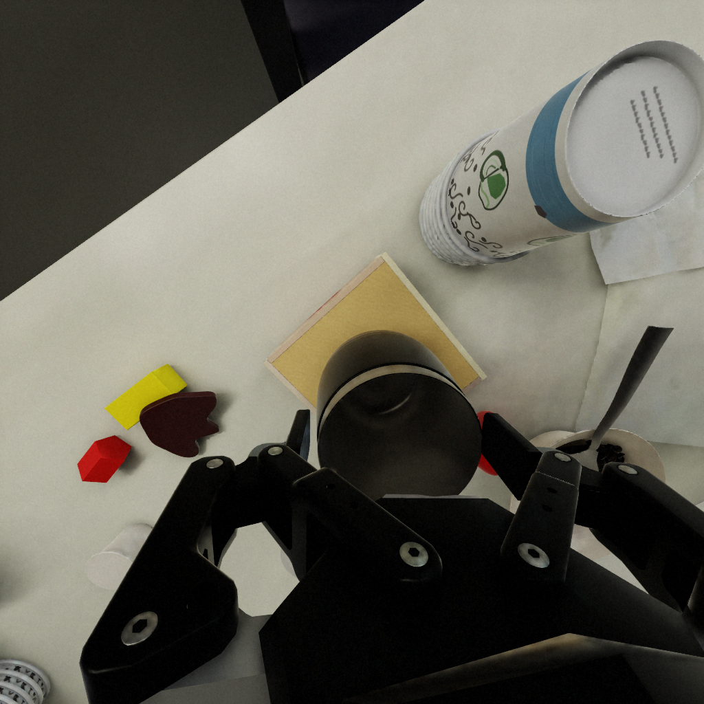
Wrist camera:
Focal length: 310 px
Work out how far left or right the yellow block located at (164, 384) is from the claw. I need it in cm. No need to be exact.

I'd say 19 centimeters left.

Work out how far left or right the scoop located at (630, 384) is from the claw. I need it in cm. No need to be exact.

I'd say 20 centimeters right.

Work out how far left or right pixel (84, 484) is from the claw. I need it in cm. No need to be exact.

I'd say 31 centimeters left.

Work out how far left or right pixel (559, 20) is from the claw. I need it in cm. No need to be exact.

I'd say 15 centimeters right.

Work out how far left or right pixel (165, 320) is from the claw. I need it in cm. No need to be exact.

I'd say 20 centimeters left.

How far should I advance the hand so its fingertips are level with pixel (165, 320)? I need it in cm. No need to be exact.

That'd be 15 centimeters.

